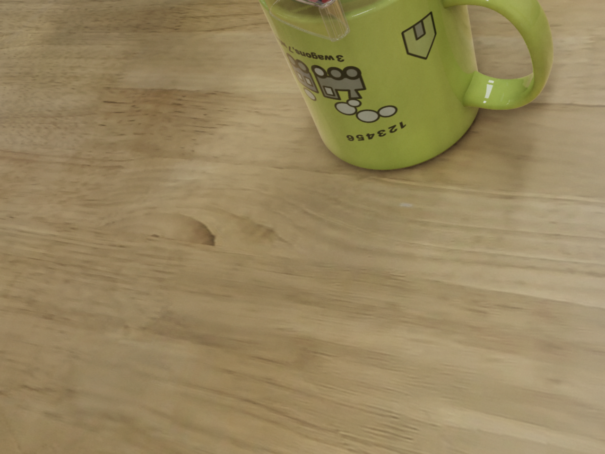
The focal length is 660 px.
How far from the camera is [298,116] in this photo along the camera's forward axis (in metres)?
0.364

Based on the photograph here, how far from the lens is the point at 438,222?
11.78 inches

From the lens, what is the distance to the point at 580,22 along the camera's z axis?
0.335m

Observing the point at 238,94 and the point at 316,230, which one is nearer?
the point at 316,230

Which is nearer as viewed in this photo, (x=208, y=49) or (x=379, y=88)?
(x=379, y=88)

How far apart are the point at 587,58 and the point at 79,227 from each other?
28.3 centimetres

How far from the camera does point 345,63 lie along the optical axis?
0.871 ft

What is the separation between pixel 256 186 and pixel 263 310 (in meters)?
0.073

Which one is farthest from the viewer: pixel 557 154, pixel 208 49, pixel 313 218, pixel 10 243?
pixel 208 49

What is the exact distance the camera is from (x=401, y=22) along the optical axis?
0.251 m

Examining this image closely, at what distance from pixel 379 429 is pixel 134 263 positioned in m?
0.159

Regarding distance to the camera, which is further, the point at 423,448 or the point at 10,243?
the point at 10,243

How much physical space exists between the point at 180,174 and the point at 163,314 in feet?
0.284

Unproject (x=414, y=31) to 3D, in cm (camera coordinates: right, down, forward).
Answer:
(4.4, -7.6, 25.7)

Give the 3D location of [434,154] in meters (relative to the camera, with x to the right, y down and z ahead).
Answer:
(0.063, -0.035, 0.316)

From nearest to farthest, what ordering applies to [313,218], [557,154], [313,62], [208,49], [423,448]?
1. [423,448]
2. [313,62]
3. [557,154]
4. [313,218]
5. [208,49]

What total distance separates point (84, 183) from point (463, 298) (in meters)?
0.236

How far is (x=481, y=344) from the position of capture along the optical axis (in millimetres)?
263

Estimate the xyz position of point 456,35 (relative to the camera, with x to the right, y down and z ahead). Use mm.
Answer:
(65, -80, 277)

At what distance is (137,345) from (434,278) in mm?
145

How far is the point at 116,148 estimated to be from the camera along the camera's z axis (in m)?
0.399

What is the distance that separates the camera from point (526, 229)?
0.931ft

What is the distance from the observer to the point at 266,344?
29.5 cm
